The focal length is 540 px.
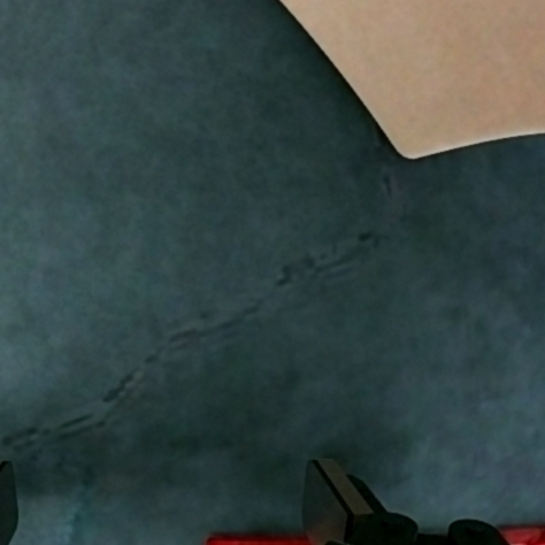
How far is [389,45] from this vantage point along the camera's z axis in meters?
0.11

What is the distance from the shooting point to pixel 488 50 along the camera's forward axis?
0.09 metres

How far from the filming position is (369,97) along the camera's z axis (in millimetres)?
141

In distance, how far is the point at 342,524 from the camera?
0.11 metres

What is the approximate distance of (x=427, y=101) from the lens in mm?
118

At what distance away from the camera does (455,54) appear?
9.6 centimetres

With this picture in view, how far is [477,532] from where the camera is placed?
9.9 centimetres
